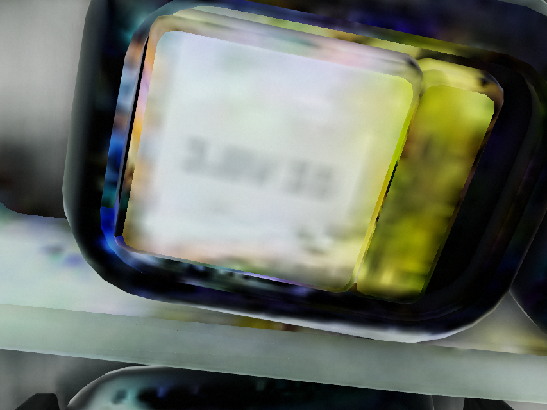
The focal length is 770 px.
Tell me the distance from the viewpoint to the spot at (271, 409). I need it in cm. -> 10
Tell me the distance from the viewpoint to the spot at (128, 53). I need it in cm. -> 7
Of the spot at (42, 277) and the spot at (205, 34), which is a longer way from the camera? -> spot at (42, 277)
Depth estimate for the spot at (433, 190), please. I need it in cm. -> 8
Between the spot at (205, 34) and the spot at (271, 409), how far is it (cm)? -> 5
